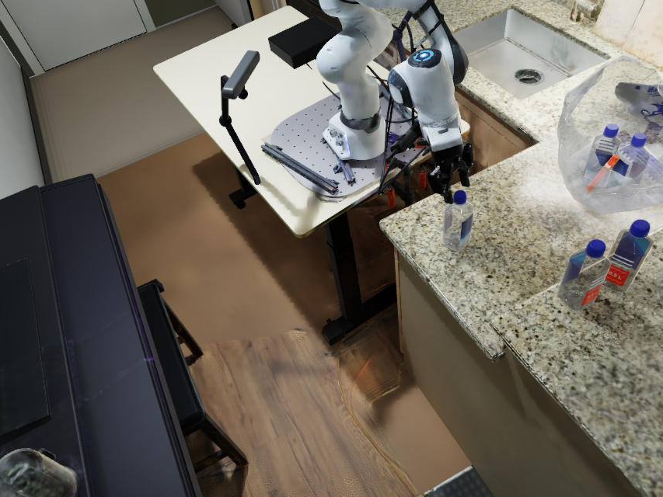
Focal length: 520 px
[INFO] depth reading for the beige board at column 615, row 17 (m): 1.83
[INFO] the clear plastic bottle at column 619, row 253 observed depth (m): 1.04
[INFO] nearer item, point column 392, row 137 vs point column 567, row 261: point column 567, row 261
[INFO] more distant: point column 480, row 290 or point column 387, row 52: point column 387, row 52
